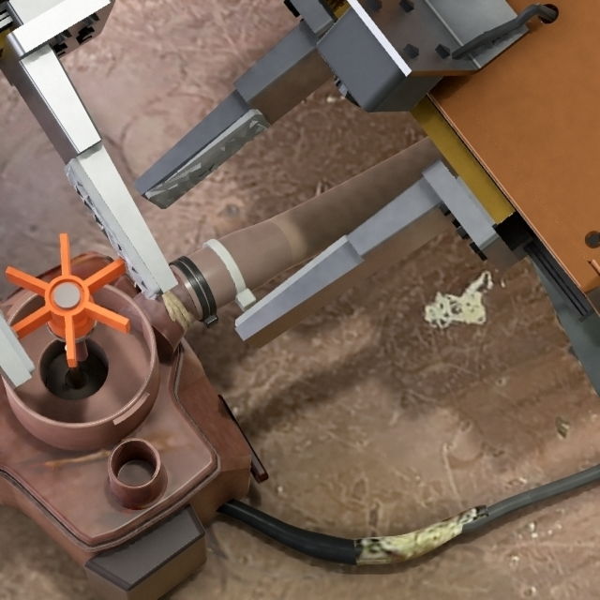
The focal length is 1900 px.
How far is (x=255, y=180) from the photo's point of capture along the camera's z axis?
0.629m

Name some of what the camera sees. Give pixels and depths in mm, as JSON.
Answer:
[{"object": "orange impeller", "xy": [76, 307], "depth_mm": 473}, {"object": "power cord", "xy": [281, 530], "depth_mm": 579}]

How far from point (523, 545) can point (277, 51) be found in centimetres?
17.7

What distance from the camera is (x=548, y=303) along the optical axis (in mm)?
617

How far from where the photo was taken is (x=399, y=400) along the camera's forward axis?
0.604m

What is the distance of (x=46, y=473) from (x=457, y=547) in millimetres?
134

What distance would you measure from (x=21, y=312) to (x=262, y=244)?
7.3 cm

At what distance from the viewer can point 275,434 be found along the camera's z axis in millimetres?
599

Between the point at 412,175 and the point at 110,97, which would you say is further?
the point at 110,97

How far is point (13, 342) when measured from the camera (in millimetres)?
459

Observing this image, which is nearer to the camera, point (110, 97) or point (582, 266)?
point (582, 266)

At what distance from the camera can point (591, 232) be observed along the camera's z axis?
48.3 centimetres

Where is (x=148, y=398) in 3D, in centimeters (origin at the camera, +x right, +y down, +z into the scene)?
(-4.3, 2.8, 53.6)

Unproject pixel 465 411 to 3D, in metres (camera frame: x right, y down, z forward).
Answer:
(0.053, 0.035, 0.603)

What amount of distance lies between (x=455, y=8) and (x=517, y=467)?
16.5 cm

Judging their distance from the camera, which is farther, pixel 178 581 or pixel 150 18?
pixel 150 18

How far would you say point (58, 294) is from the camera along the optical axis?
47.2cm

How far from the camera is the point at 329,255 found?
0.514 meters
